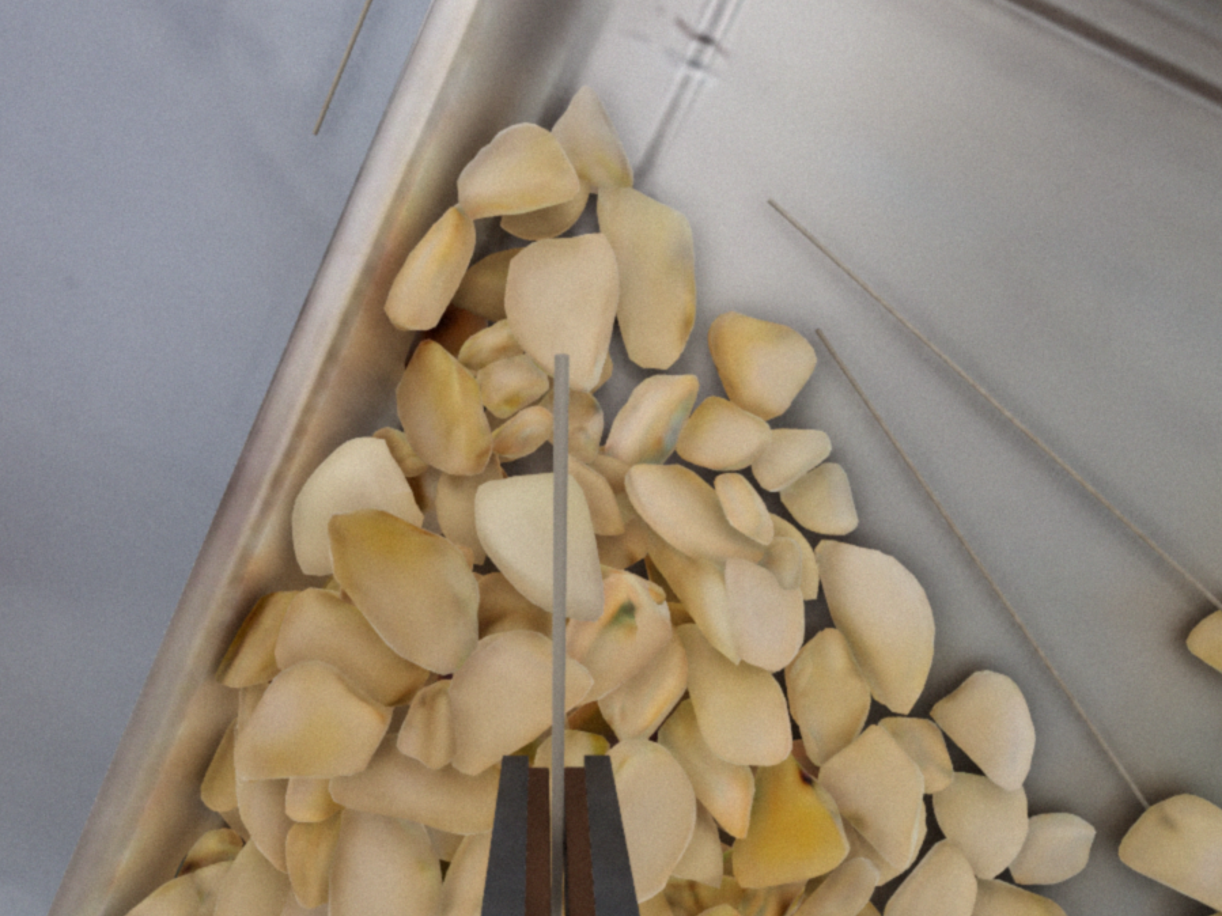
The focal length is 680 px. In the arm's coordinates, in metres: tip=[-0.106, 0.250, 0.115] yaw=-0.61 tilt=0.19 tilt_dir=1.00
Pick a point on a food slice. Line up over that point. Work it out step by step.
Food slice: at (446, 396)
Going straight down, the gripper lands at: (552, 596)
Gap right in the image ~ -0.026 m
Gap up in the image ~ 0.054 m
Image right, in the arm's axes = (cos(yaw), sin(yaw)) = (cos(-0.61), sin(-0.61)) = (0.820, -0.573)
Image up, in the arm's axes = (-sin(yaw), cos(yaw)) = (0.573, 0.820)
Move = gap right * image right + gap up * image up = -0.026 * (0.820, -0.573) + 0.054 * (0.573, 0.820) = (0.010, 0.059) m
Target = tip + move = (-0.106, 0.250) + (0.010, 0.059) = (-0.096, 0.309) m
Distance to move = sqrt(0.010**2 + 0.059**2) = 0.060 m
Lined up to begin with (within 0.02 m)? 0.060 >= 0.02, so no
